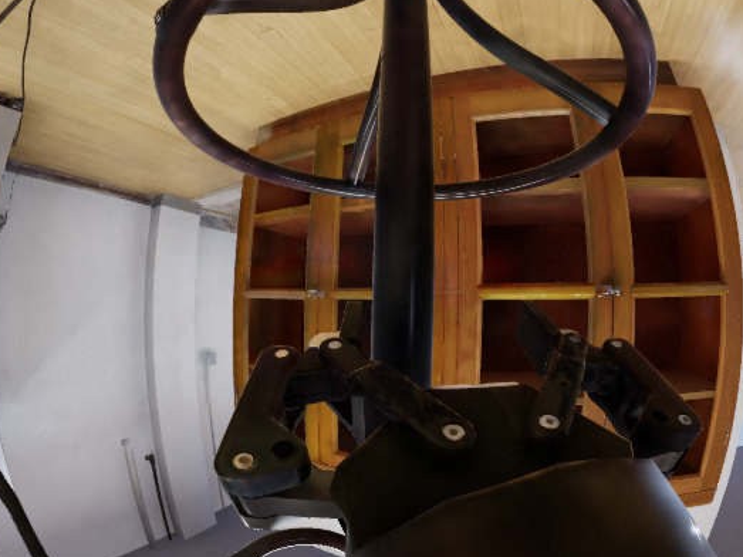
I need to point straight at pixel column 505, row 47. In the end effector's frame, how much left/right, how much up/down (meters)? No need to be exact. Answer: 0.06 m right and 0.16 m up
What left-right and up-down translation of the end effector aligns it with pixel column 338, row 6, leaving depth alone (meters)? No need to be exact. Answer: 0.06 m left and 0.18 m up
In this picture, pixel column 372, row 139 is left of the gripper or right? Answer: left
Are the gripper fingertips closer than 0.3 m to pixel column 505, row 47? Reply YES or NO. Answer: YES
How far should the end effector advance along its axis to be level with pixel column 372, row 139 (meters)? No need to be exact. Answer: 0.19 m
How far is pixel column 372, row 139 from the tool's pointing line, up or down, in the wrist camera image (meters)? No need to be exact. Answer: 0.09 m up
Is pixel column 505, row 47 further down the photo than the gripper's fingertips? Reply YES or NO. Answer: NO
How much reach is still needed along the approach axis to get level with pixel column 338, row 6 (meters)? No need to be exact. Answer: 0.06 m
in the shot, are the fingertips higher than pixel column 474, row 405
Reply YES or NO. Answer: YES
